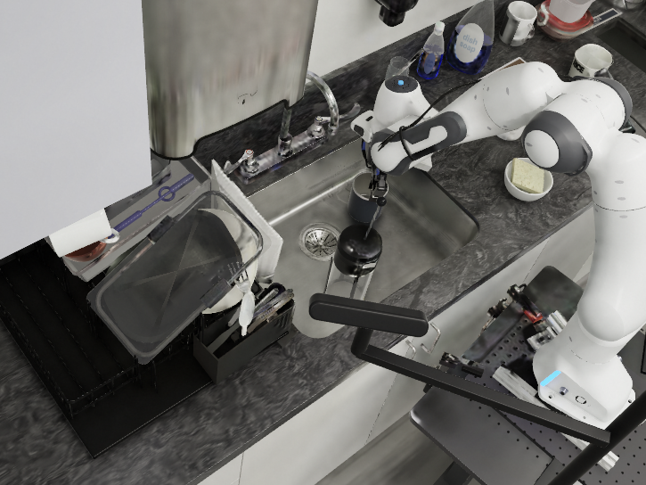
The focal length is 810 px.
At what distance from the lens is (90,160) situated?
1.12 metres

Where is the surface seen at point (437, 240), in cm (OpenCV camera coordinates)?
(28.9, -0.6, 203.1)

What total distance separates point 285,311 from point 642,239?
2.147 feet

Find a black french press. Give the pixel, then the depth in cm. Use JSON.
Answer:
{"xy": [346, 285], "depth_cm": 178.1}

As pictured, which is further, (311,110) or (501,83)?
(311,110)

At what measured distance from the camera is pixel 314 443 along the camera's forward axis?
75.00 inches

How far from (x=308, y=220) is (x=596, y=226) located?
2.635ft

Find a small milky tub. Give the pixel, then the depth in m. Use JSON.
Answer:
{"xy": [563, 2], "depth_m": 2.248}

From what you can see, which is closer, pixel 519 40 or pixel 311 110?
pixel 311 110

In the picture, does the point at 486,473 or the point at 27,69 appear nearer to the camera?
the point at 27,69

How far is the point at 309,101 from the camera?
197.8cm

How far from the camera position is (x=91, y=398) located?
1.51 metres

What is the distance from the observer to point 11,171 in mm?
1033

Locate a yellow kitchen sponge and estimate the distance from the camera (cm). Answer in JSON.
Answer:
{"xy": [530, 175], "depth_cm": 193.7}

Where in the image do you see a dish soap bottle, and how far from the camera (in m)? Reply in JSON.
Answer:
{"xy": [469, 50], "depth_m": 2.131}

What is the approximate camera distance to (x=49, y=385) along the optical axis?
1.51 meters

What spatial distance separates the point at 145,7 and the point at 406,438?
1620 mm

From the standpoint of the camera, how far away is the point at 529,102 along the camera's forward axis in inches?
54.32

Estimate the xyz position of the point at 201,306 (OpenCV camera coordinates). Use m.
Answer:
(-0.217, 0.114, 1.449)

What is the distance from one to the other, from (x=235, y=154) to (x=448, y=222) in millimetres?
547

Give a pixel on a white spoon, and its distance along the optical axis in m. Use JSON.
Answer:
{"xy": [246, 305], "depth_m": 1.474}

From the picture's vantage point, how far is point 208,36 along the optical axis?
4.146 feet
